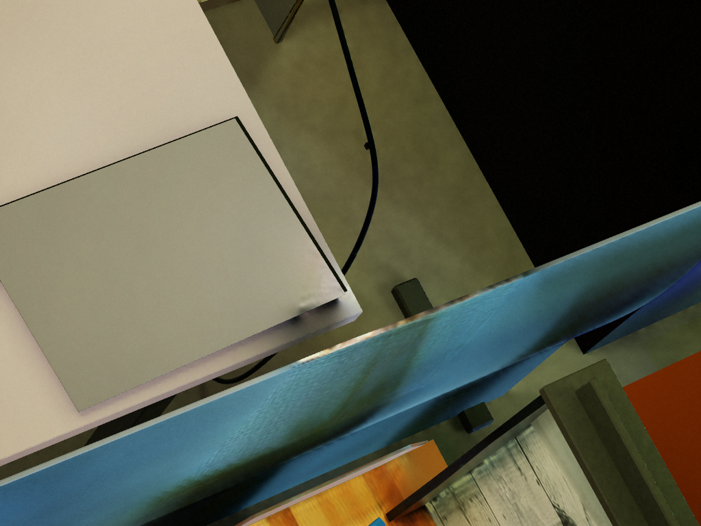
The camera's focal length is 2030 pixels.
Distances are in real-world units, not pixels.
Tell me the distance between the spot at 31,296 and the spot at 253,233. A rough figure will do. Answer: My estimate is 0.2 meters.
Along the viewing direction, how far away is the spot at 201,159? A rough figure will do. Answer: 2.0 meters, roughly.
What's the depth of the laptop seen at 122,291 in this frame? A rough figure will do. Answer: That's 1.9 meters.
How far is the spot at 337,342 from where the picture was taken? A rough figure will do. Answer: Around 2.8 meters.
